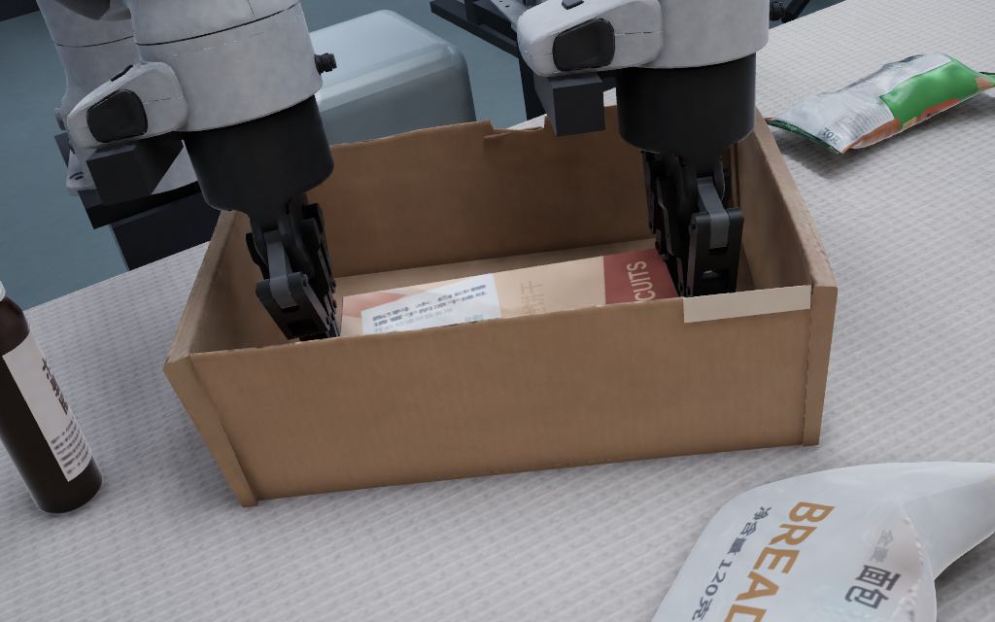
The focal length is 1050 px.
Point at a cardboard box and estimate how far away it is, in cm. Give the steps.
Pixel: (572, 366)
Edges: (176, 394), (830, 267)
Size in pixels = √((830 − 176)² + (394 − 267)²) = 666 px
True size ≈ 35.8 cm
Distance = focal length × true size ÷ size in pixels = 1050 × 35.8 ÷ 666 = 56.4 cm
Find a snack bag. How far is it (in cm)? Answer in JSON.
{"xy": [853, 117], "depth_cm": 85.1}
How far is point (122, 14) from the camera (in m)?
0.587
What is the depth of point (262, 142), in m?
0.546
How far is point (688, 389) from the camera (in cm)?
58.0
